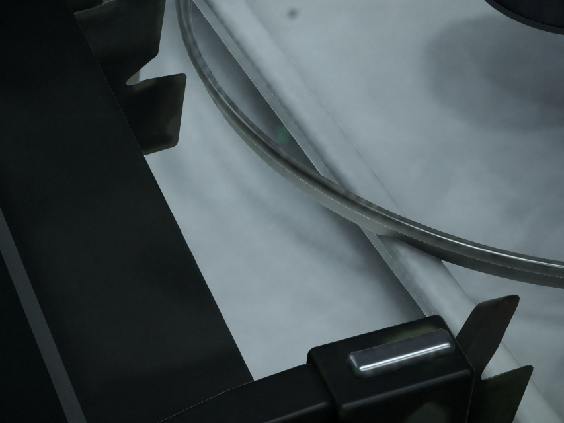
Q1. depth from camera for the spot at pixel <356, 399>
A1. approximately 33.2 cm

Q2. Which is nearer to the camera, would you say: the spot at pixel <24, 189> or the spot at pixel <365, 420>?
A2. the spot at pixel <365, 420>

Q3. I want to know how far the spot at pixel <356, 399> is from the spot at pixel <0, 378>.
A3. approximately 7.3 cm

Q4. Find the distance between the spot at pixel <0, 378> and the camera.
A4. approximately 37.2 cm

Q5. Which is more close to camera, the spot at pixel <391, 266> or the spot at pixel <22, 281>?
A5. the spot at pixel <22, 281>

